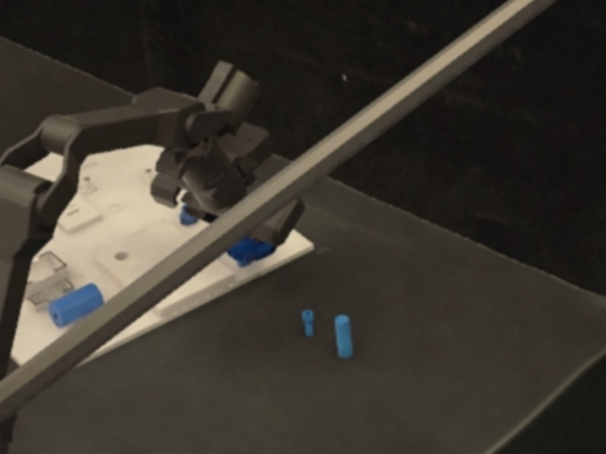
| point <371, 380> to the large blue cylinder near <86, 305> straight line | 1.2 ft. |
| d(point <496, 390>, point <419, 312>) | 0.6 ft. |
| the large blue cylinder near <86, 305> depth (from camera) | 11.9 ft. |
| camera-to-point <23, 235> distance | 10.6 ft. |
